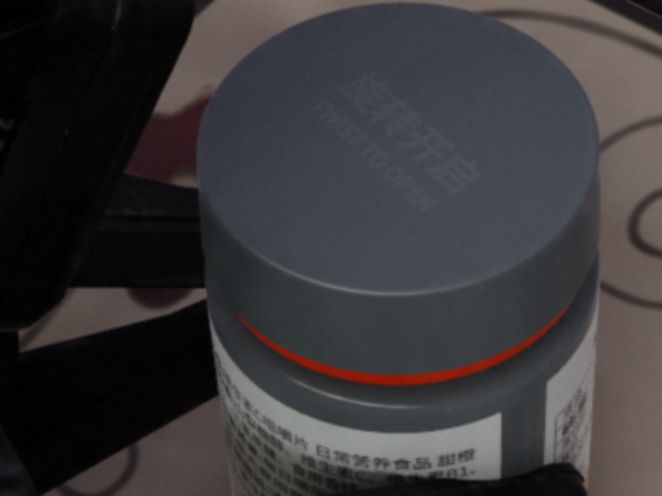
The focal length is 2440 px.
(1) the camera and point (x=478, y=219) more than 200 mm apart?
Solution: Yes
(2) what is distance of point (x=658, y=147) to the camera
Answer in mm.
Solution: 442 mm
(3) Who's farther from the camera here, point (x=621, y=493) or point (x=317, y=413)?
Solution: Point (x=621, y=493)
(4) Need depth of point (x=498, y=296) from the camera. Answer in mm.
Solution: 294 mm
